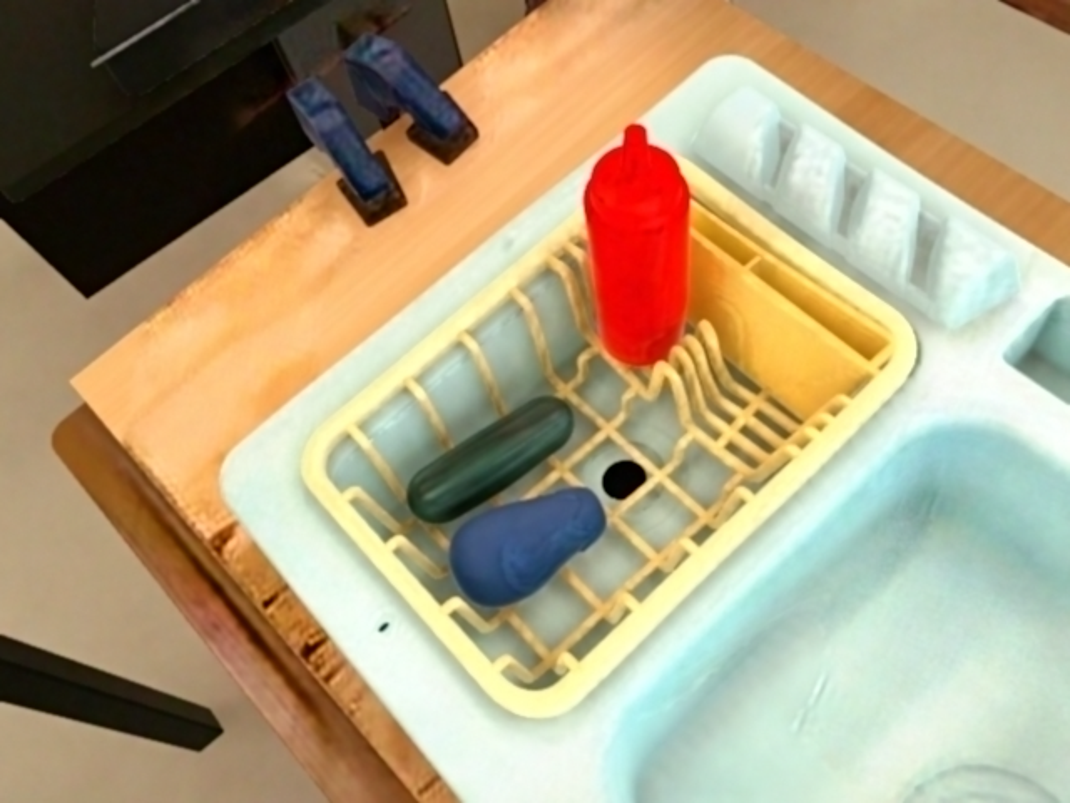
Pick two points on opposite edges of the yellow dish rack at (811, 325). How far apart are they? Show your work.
Physical size ≈ 18.3 cm
Opposite edges: (408, 603), (792, 237)
Size in the image = √((792 − 408)² + (603 − 237)²) = 530 px
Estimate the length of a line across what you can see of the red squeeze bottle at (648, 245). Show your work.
Physical size ≈ 3.3 cm
Opposite edges: (588, 245), (690, 245)
Size in the image = 690 − 588 = 102 px
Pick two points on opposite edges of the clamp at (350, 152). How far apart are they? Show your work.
Physical size ≈ 7.8 cm
Opposite edges: (307, 79), (388, 217)
Size in the image = √((388 − 307)² + (217 − 79)²) = 160 px
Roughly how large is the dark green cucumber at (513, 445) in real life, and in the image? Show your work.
Physical size ≈ 7.1 cm
Opposite edges: (412, 513), (571, 407)
Size in the image = √((571 − 412)² + (513 − 407)²) = 191 px
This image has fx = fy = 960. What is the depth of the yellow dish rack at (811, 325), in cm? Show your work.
Depth = focal length × physical size / size in the image = 960 × 18.3 / 530 = 33.1 cm
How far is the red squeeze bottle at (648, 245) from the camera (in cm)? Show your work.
Depth = focal length × physical size / size in the image = 960 × 3.3 / 102 = 31.1 cm
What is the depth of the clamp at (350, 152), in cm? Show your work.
Depth = focal length × physical size / size in the image = 960 × 7.8 / 160 = 46.8 cm
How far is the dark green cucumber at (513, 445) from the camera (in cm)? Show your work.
Depth = focal length × physical size / size in the image = 960 × 7.1 / 191 = 35.7 cm
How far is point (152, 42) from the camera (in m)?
0.650
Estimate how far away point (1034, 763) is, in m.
0.312
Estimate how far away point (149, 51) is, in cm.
65.2
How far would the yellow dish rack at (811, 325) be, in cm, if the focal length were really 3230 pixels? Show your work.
Depth = focal length × physical size / size in the image = 3230 × 18.3 / 530 = 111.5 cm
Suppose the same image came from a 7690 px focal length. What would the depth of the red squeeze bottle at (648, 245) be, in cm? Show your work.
Depth = focal length × physical size / size in the image = 7690 × 3.3 / 102 = 248.8 cm
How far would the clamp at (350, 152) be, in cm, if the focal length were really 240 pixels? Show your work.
Depth = focal length × physical size / size in the image = 240 × 7.8 / 160 = 11.7 cm
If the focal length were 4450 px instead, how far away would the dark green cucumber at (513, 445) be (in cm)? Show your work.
Depth = focal length × physical size / size in the image = 4450 × 7.1 / 191 = 165.4 cm
